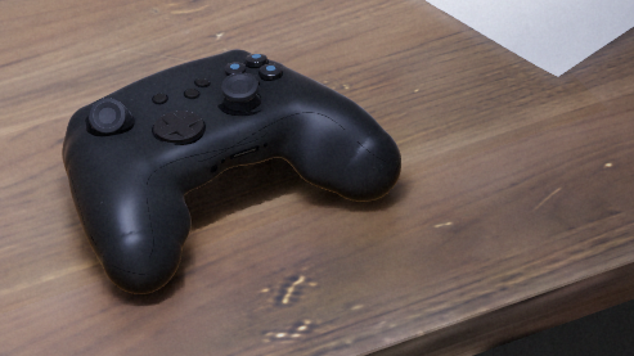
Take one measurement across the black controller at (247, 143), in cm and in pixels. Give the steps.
Real size ≈ 14.2 cm
Opposite edges: (77, 214), (352, 100)
Apparent size = √((352 − 77)² + (214 − 100)²) = 298 px
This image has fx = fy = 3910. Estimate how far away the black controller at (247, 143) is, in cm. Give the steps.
Distance from the camera = focal length × real size / apparent size = 3910 × 14.2 / 298 = 186.3 cm
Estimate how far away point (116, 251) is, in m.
1.74
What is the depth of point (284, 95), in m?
1.80
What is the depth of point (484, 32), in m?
1.92
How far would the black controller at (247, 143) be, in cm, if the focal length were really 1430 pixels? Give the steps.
Distance from the camera = focal length × real size / apparent size = 1430 × 14.2 / 298 = 68.1 cm
